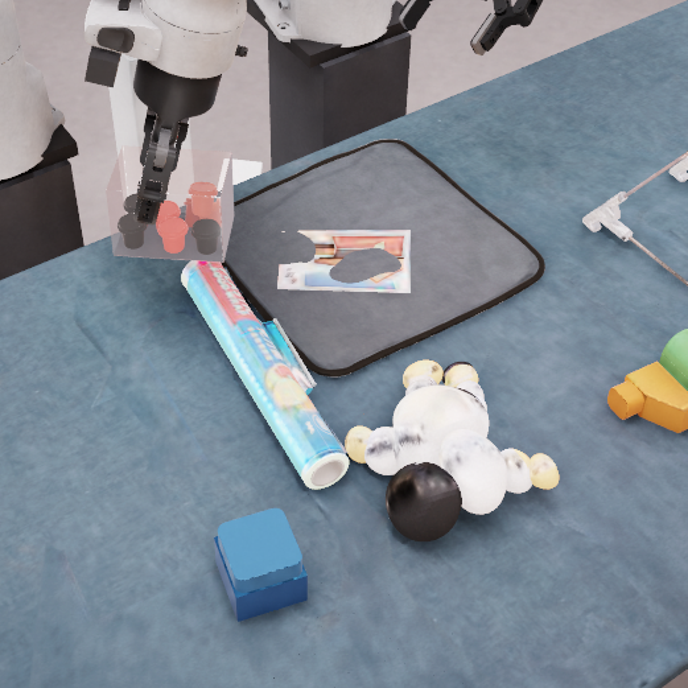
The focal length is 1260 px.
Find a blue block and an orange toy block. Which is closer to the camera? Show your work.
Blue block: pixel (274, 561), depth ≈ 102.9 cm
Orange toy block: pixel (658, 392), depth ≈ 118.3 cm
Depths: 102.9 < 118.3
Closer to the camera: blue block
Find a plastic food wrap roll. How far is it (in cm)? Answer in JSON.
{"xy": [322, 449], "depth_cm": 112.6}
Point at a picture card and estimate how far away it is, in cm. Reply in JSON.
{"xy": [398, 244], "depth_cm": 137.4}
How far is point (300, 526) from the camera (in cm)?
112.1
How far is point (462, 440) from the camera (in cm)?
108.9
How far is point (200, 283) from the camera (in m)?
1.29
